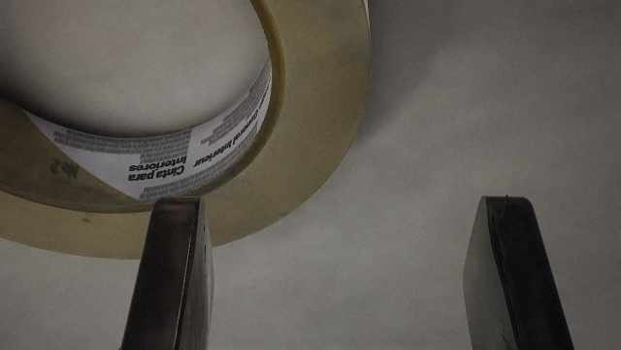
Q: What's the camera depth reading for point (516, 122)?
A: around 0.181 m
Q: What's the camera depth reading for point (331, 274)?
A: around 0.226 m
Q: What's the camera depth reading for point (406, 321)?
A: around 0.244 m
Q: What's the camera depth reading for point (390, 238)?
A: around 0.213 m
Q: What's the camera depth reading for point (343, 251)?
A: around 0.218 m
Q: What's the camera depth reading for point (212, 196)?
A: around 0.164 m
